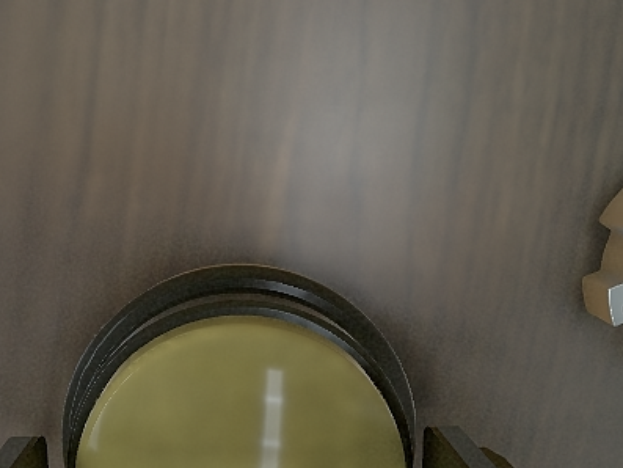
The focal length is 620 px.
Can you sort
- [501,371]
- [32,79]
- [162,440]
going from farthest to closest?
1. [501,371]
2. [32,79]
3. [162,440]

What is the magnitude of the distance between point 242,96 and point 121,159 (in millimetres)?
33

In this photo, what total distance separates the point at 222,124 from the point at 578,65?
0.289ft

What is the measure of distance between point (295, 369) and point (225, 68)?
2.93 inches

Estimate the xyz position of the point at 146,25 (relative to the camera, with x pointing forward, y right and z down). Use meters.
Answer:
(0.148, -0.040, -0.050)

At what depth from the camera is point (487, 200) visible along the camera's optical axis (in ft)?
0.535

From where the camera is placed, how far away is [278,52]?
0.153m

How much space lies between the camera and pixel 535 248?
6.54 inches

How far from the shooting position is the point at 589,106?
0.164 m

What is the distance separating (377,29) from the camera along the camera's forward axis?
0.510 ft

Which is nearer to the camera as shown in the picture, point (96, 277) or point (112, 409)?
point (112, 409)

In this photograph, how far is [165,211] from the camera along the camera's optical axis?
15.3cm

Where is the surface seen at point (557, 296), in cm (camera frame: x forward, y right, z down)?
(16.8, 6.3, 1.6)

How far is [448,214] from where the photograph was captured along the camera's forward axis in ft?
0.532

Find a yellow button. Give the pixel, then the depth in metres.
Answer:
(280, 380), 0.125 metres

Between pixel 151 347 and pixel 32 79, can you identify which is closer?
pixel 151 347

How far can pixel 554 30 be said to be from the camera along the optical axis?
161 millimetres
